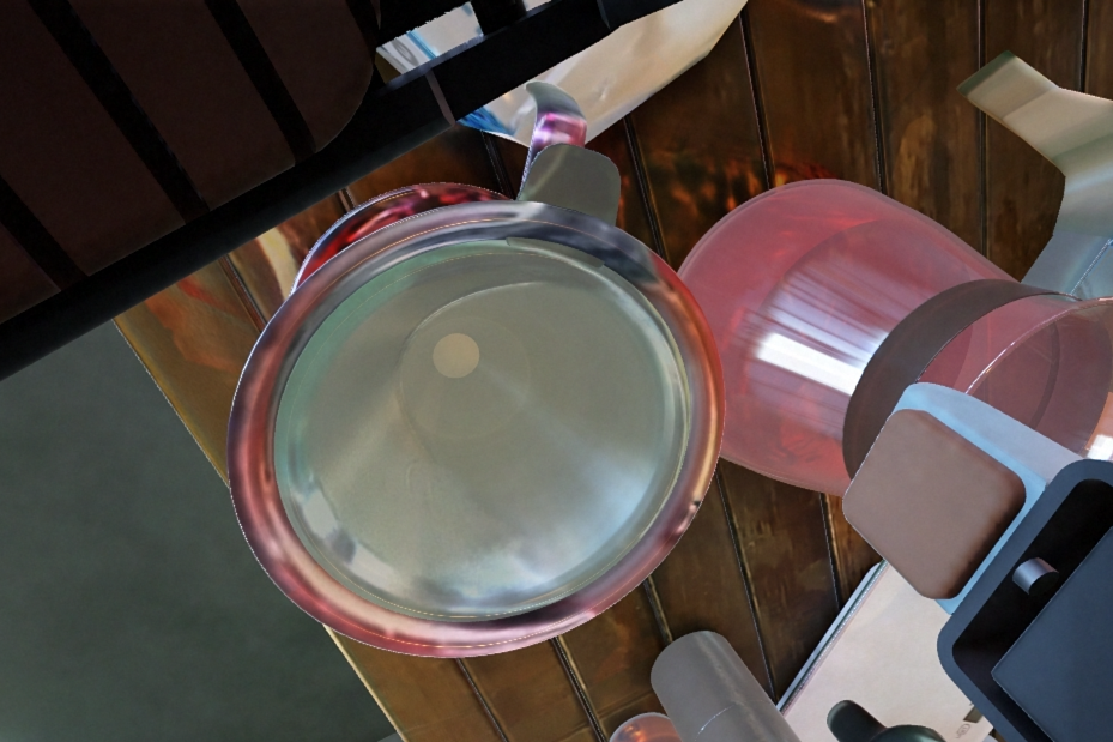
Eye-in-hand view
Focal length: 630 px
Question: Which one is closer to the lens, the grey coffee grinder at 712,722 or the coffee filter at 538,468, in this image?
Answer: The coffee filter

Question: Estimate the coffee filter at 538,468's real width, not how big it looks in the image.
Answer: Roughly 100 mm

Question: Tell me how far into the scene the red coffee dripper sits, measured from the camera.
Answer: Roughly 146 mm

